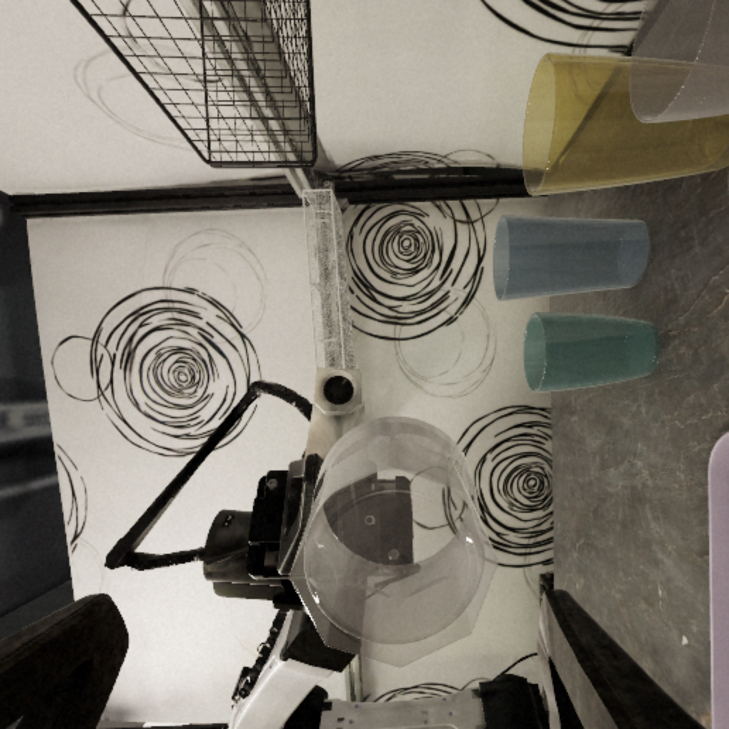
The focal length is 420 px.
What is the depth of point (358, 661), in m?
0.813
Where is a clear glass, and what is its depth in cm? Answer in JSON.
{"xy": [389, 587], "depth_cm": 13.7}
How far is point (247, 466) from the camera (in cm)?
81.3
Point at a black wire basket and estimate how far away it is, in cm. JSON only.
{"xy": [312, 98], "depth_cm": 33.5}
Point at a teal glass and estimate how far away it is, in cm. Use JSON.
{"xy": [620, 342], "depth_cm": 39.2}
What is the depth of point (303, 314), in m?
0.789
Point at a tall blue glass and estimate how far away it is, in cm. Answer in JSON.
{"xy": [548, 245], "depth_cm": 40.0}
